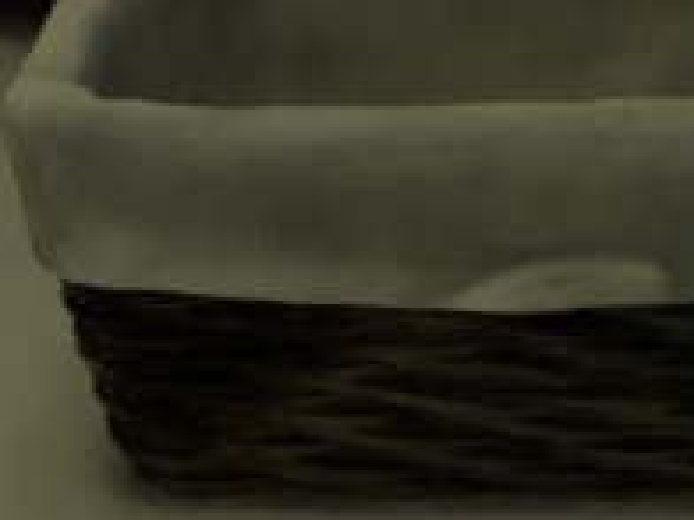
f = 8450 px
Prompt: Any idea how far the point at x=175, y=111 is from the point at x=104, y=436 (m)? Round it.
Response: 0.1

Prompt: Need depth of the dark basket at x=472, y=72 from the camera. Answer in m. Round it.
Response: 1.8

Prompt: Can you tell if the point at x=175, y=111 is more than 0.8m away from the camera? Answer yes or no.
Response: Yes

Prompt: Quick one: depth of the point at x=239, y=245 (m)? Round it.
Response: 1.7

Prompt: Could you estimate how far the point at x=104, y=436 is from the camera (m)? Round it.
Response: 1.7

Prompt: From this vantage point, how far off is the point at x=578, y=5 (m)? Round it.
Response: 1.8

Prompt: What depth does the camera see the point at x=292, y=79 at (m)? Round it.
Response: 1.8

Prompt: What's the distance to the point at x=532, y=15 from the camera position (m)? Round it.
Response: 1.8

